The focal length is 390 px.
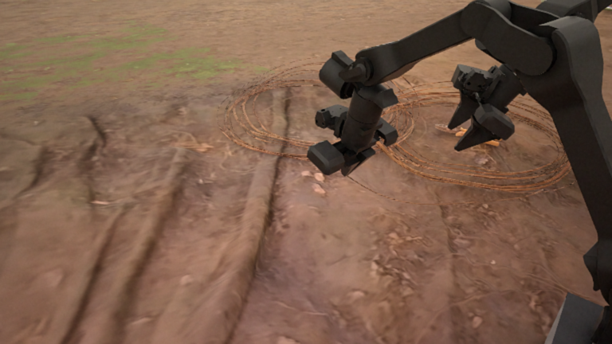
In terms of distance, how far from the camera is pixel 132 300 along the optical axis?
26.87 inches

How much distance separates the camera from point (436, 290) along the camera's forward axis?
2.233ft

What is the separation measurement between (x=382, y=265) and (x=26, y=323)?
2.077ft

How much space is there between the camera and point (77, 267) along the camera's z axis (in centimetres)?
74.8

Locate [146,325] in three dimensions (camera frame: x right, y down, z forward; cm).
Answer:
(-26.1, 25.0, 63.4)

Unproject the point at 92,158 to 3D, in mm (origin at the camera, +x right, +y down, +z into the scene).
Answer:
(-612, -38, 1115)

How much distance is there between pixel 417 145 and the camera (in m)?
1.142

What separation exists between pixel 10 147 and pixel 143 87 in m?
0.552

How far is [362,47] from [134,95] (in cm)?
115.6

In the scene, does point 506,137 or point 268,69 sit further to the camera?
point 268,69

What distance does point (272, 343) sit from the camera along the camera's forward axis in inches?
23.05

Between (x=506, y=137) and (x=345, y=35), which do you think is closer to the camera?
(x=506, y=137)

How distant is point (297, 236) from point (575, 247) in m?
0.565

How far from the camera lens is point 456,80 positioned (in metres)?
0.678

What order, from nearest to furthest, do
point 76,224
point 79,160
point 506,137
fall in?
point 506,137 → point 76,224 → point 79,160

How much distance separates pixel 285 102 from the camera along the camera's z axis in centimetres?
142.0

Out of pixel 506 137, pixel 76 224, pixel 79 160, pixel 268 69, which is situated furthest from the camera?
pixel 268 69

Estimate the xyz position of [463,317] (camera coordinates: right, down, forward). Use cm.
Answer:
(25.8, 23.9, 63.7)

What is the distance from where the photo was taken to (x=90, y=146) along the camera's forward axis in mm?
1180

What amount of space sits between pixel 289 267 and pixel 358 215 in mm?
202

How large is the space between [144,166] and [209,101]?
1.434 feet

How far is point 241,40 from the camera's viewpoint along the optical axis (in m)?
2.269

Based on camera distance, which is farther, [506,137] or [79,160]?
[79,160]
